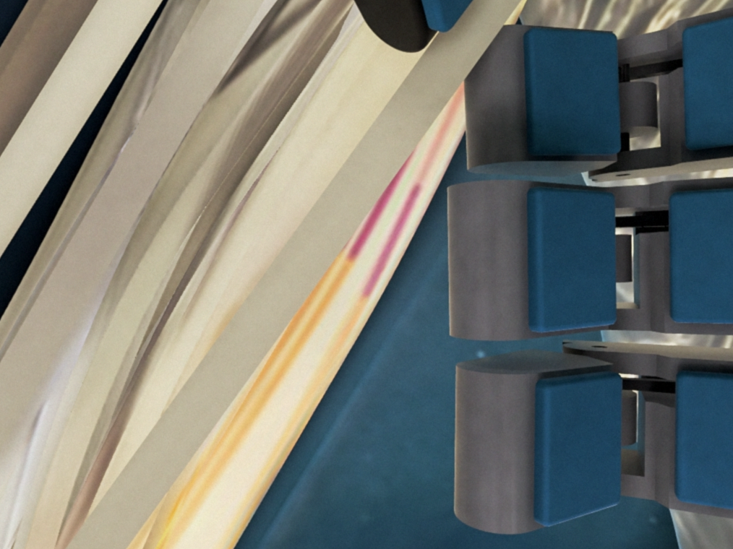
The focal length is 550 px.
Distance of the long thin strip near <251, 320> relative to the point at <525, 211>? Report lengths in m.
0.050
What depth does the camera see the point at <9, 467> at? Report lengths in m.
0.157
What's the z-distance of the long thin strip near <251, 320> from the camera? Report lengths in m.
0.098
